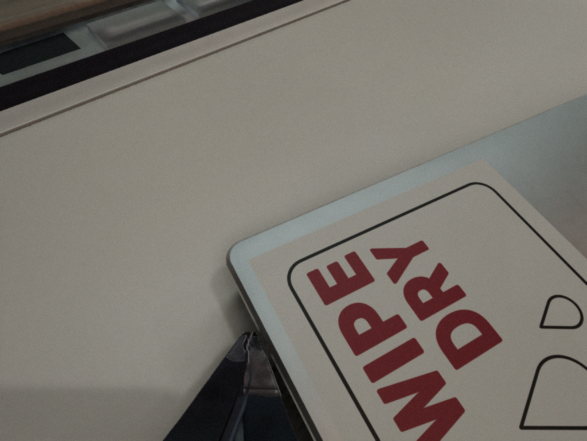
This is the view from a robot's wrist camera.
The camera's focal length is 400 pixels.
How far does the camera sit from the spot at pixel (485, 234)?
120 mm.
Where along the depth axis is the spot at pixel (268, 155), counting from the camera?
162 mm.
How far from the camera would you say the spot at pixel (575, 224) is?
124 mm.
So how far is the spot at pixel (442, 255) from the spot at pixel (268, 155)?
80 mm.
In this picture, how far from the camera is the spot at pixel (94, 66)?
188 mm.
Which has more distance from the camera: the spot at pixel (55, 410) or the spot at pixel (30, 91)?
The spot at pixel (30, 91).
